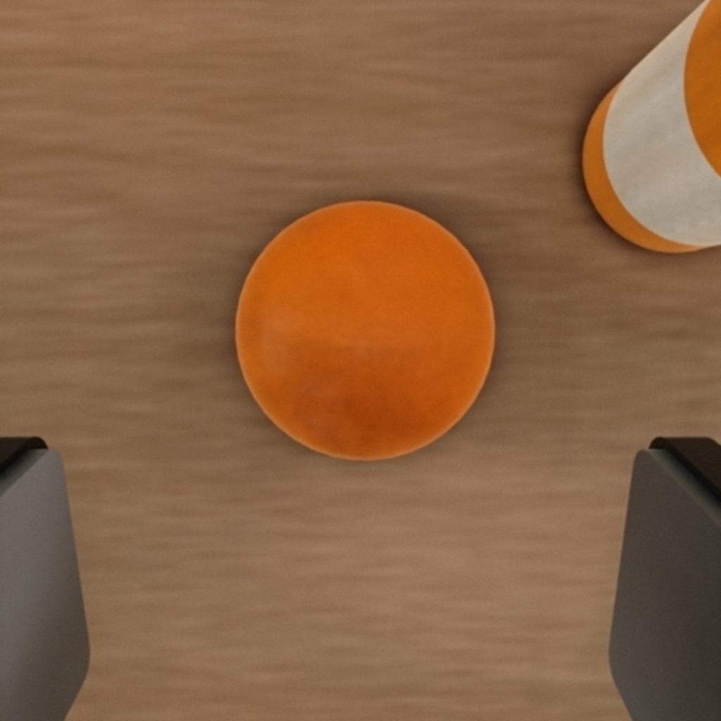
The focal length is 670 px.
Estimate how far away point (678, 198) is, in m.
0.12
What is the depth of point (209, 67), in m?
0.15
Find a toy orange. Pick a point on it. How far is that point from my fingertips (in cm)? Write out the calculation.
Where the fingertips would meet: pixel (349, 543), depth ≈ 8.0 cm
Toy orange: pixel (341, 337), depth ≈ 10.7 cm
Forward = object depth - fingertip depth = 10.7 - 8.0 = 2.7 cm
Right of the fingertips ≈ -0.2 cm
Down from the fingertips ≈ -2.6 cm
Distance = sqrt(forward^2 + right^2 + down^2) = sqrt(2.7^2 + (-0.2)^2 + (-2.6)^2) = 3.8 cm
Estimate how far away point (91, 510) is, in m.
0.16
